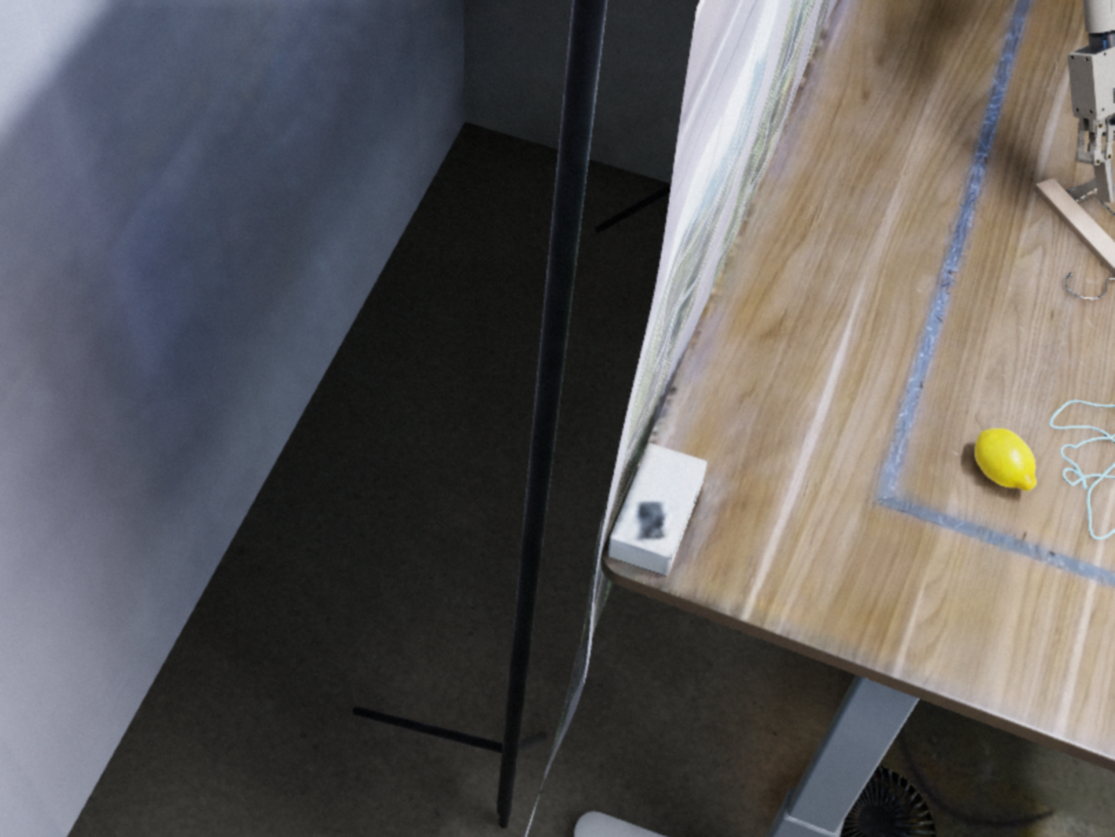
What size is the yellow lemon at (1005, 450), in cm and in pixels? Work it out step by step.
Real size: about 6.7 cm
Opposite edges: (1005, 429), (1005, 486)
Size in the image = 486 - 429 = 57 px
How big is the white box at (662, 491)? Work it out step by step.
Real size: about 14.6 cm
Opposite edges: (635, 565), (678, 451)
Size in the image = sqrt((678 - 635)^2 + (565 - 451)^2) = 122 px
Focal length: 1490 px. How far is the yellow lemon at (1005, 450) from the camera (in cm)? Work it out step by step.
Depth = focal length * real size / size in the image = 1490 * 6.7 / 57 = 175.1 cm
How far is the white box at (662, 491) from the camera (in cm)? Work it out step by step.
Depth = focal length * real size / size in the image = 1490 * 14.6 / 122 = 178.3 cm
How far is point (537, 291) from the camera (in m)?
3.073
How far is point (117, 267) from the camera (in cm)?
202.4
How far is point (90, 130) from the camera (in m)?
1.853
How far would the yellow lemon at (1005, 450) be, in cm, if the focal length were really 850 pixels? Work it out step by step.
Depth = focal length * real size / size in the image = 850 * 6.7 / 57 = 99.9 cm
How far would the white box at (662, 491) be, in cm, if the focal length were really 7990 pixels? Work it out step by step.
Depth = focal length * real size / size in the image = 7990 * 14.6 / 122 = 956.2 cm
